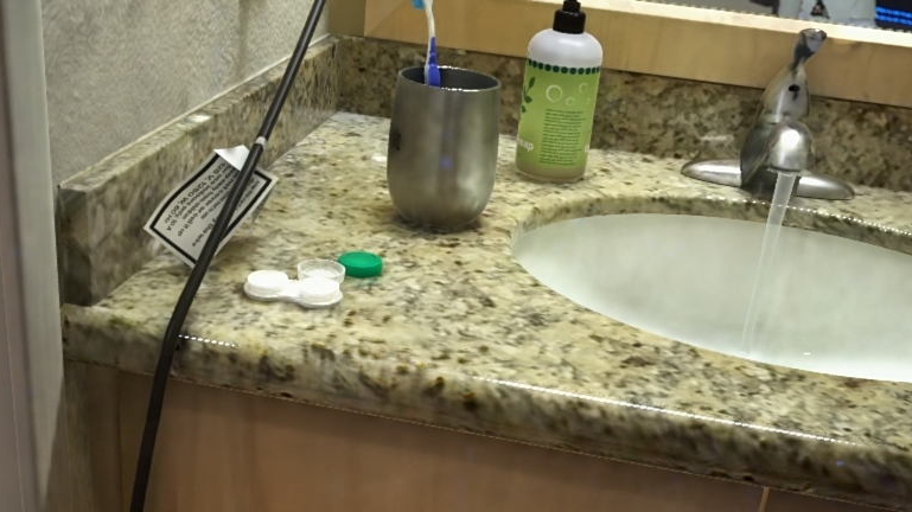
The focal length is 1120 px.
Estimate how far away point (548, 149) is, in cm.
99.4
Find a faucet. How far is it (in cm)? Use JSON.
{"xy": [784, 149], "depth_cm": 92.0}
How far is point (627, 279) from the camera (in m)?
1.044
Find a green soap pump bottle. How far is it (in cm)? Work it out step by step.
Location: (548, 141)
Opposite edges: (549, 181), (567, 34)
Span in pixels = √((567 - 549)² + (181 - 34)²) = 148 px
Physical span ≈ 12.8 cm
Depth = focal length × physical span / span in pixels = 1120 × 12.8 / 148 = 96.9 cm
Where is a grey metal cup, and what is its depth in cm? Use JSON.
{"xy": [464, 112], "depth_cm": 82.6}
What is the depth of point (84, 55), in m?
0.665
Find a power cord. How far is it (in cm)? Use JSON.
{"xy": [192, 286], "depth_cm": 67.6}
